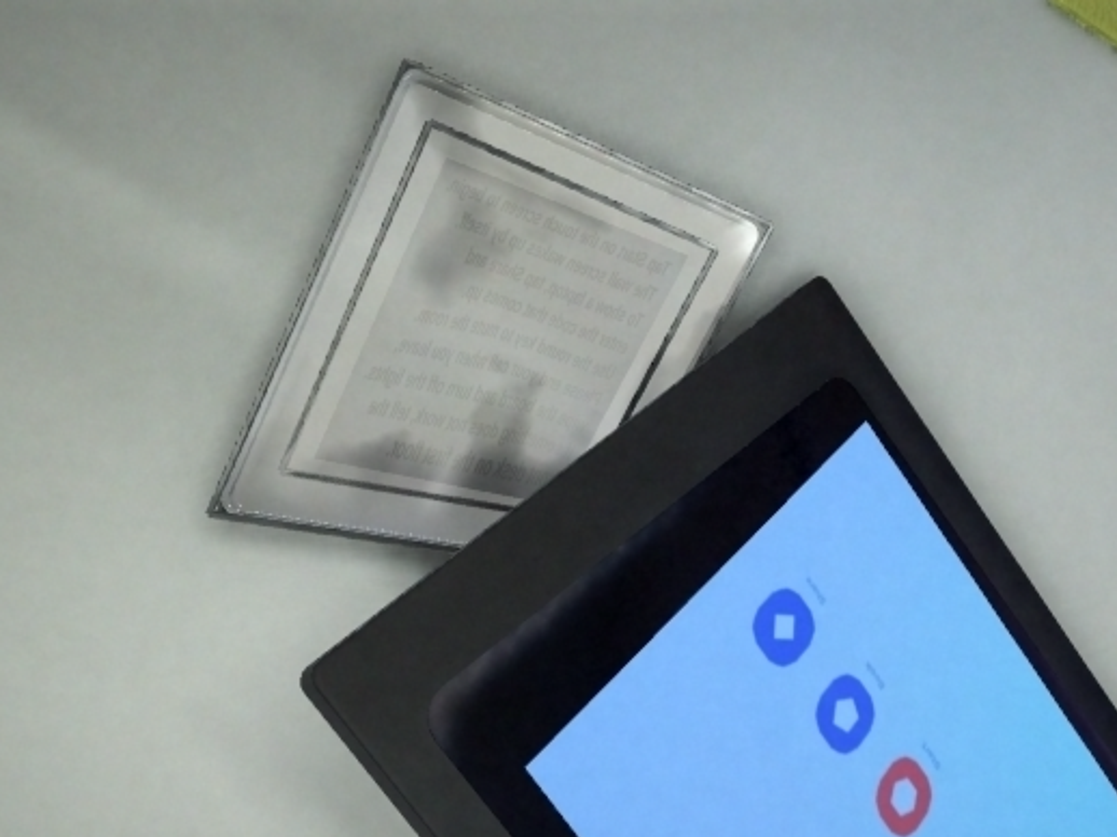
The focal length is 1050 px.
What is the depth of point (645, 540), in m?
0.265
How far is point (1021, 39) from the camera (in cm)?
34.5
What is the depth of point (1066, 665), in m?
0.340
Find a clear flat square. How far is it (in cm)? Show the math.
Location: (548, 262)
Edge pixels: (411, 547), (589, 140)
Size in pixels = sqrt((589 - 411)^2 + (547 - 140)^2) = 444 px
Real size: about 13.3 cm
Depth = focal length * real size / size in pixels = 1050 * 13.3 / 444 = 31.5 cm
